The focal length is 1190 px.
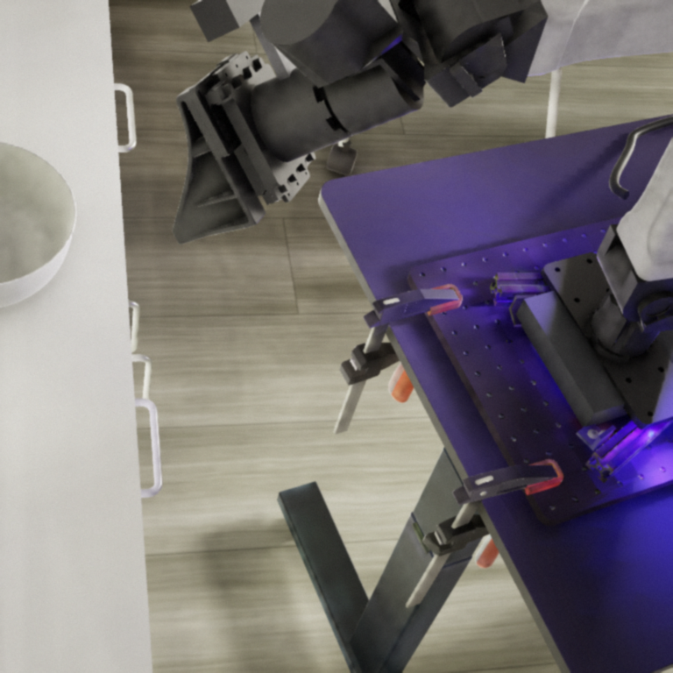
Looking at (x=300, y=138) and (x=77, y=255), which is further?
(x=77, y=255)

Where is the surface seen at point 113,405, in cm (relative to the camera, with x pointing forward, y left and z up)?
(103.3, 19.4, -6.0)

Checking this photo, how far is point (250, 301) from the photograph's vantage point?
219.0 cm

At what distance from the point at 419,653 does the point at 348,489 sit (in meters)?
0.30

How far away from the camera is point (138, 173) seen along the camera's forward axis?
2.32 meters

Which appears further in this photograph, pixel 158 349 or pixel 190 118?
pixel 158 349

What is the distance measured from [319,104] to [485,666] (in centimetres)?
130.5

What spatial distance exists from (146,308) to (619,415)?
1.17m

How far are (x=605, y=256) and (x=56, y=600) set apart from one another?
1.862 feet

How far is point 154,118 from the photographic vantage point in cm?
240.8

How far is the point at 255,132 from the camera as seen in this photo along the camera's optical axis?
798 millimetres

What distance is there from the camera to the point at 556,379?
46.13 inches

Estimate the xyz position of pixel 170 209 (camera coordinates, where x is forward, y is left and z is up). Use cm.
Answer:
(228.0, 31.9, 24.4)

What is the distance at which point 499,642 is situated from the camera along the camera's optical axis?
1898mm

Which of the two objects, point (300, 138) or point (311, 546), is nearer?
point (300, 138)

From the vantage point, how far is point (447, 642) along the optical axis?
6.173 ft

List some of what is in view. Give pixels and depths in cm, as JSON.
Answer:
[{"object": "drawer handle", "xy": [152, 492], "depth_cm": 113.0}]

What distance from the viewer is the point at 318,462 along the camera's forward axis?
2.02 meters
